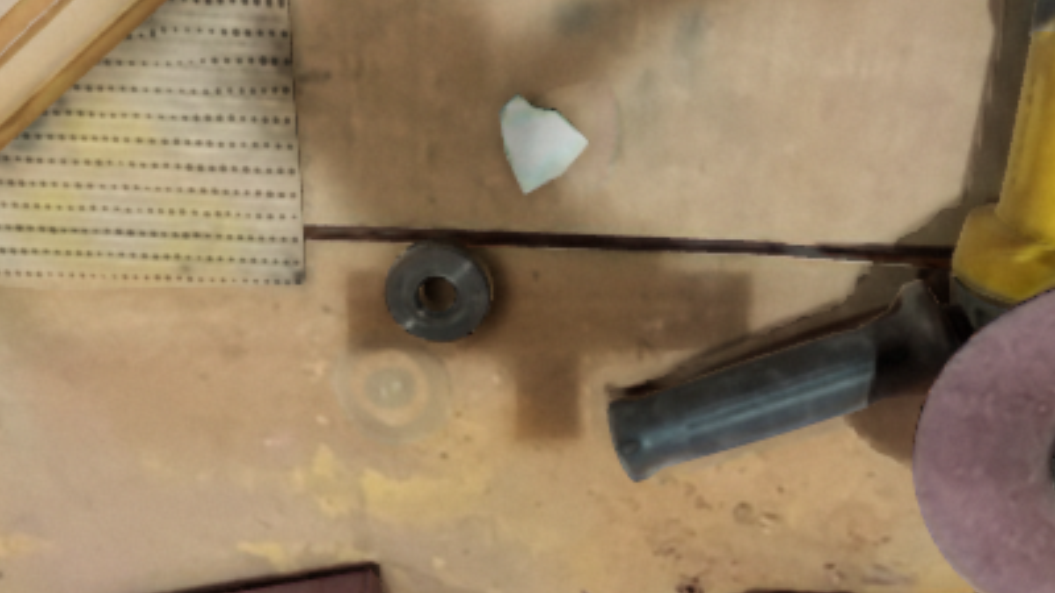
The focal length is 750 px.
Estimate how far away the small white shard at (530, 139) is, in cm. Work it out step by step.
Real size: about 3.1 cm
Edges: (501, 110), (564, 173)
Size in the image = sqrt((564 - 501)^2 + (173 - 110)^2) = 89 px
Distance = focal length * real size / size in the image = 750 * 3.1 / 89 = 26.1 cm
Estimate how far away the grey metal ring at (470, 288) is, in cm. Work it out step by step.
Real size: about 4.0 cm
Edges: (385, 289), (492, 289)
Size in the image = 492 - 385 = 107 px
Distance = focal length * real size / size in the image = 750 * 4.0 / 107 = 28.0 cm
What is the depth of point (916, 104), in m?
0.27
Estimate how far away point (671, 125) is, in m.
0.27
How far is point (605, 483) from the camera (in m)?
0.33
